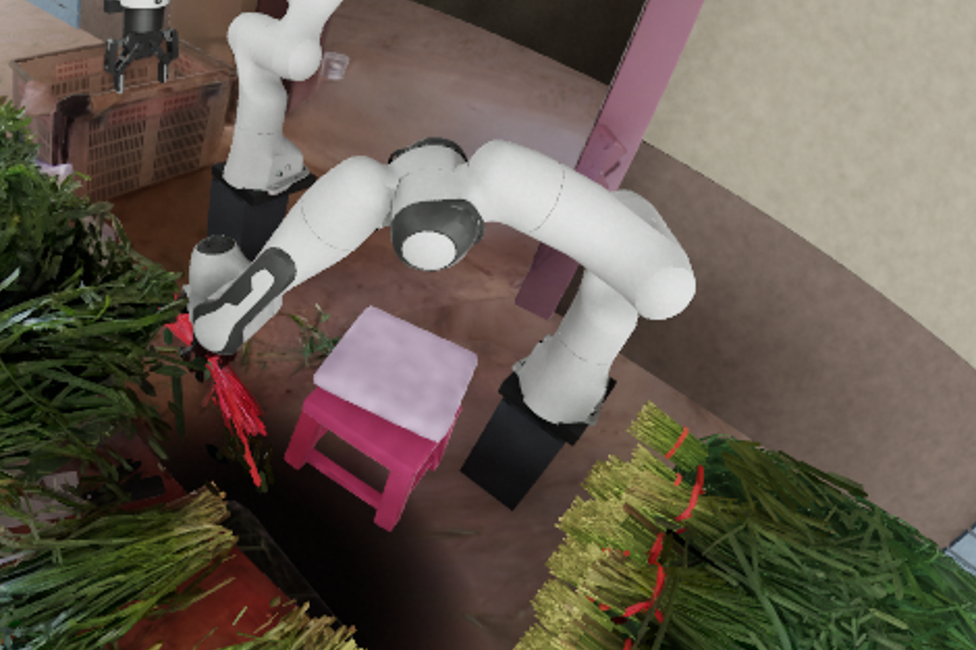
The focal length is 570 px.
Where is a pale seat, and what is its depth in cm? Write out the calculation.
Position in the image: (393, 366)
Opposite edges: (339, 342), (460, 400)
Apparent size = sqrt((460 - 339)**2 + (400 - 342)**2) = 134 px
Real size ~ 24.3 cm
Depth = focal length * real size / apparent size = 570 * 24.3 / 134 = 103.4 cm
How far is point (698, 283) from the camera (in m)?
1.41
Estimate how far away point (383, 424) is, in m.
0.94
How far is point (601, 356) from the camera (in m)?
0.88
